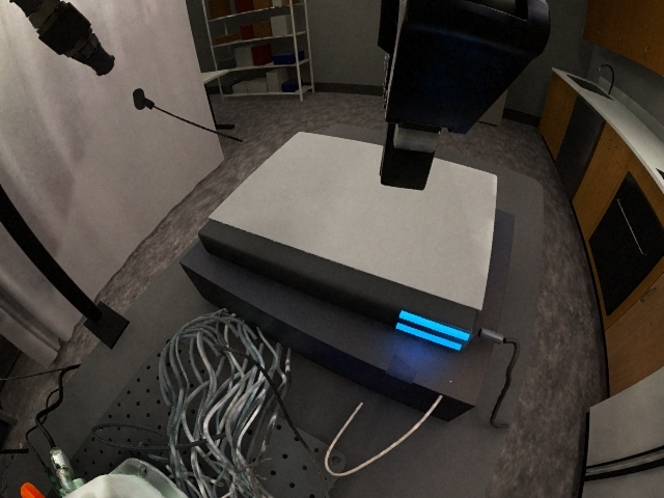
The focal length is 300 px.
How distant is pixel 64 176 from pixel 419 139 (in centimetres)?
200.9

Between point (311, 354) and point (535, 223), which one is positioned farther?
point (535, 223)

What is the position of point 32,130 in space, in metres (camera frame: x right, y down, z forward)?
(-1.622, -0.644, 0.939)

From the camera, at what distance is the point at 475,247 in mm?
304

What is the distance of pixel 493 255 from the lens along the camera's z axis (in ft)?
1.149

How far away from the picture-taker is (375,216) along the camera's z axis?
34.5 centimetres

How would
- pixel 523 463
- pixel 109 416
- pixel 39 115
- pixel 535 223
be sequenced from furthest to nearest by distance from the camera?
pixel 39 115, pixel 523 463, pixel 535 223, pixel 109 416

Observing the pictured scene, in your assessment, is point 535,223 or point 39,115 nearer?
point 535,223

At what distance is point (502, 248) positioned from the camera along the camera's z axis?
1.171 ft

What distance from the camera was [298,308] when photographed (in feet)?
1.052

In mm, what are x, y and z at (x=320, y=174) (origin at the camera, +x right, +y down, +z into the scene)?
(-17, -103, 407)

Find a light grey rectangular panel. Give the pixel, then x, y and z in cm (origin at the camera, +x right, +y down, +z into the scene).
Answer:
(324, 187), at (-1.0, -8.1, 38.7)

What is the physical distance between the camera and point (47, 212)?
1175 mm

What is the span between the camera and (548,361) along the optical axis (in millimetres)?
1195

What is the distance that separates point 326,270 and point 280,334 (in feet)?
0.367

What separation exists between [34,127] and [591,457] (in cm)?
317.4

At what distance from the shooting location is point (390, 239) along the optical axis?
1.051 ft

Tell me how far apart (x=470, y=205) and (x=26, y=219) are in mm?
2014
